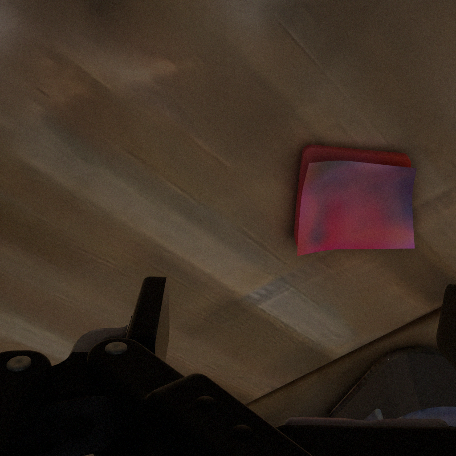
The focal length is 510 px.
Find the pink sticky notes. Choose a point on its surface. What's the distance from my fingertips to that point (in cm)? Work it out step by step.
Where the fingertips would meet: pixel (299, 290), depth: about 16.8 cm
Pink sticky notes: pixel (346, 195), depth: about 25.9 cm
Ahead = object depth - fingertip depth = 25.9 - 16.8 = 9.1 cm
Right of the fingertips: about 3.7 cm
Down from the fingertips: about -3.7 cm
Distance = sqrt(ahead^2 + right^2 + down^2) = sqrt(9.1^2 + 3.7^2 + (-3.7)^2) = 10.5 cm
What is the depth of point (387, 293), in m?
0.328
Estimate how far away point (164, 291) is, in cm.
14.1
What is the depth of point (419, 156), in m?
0.252
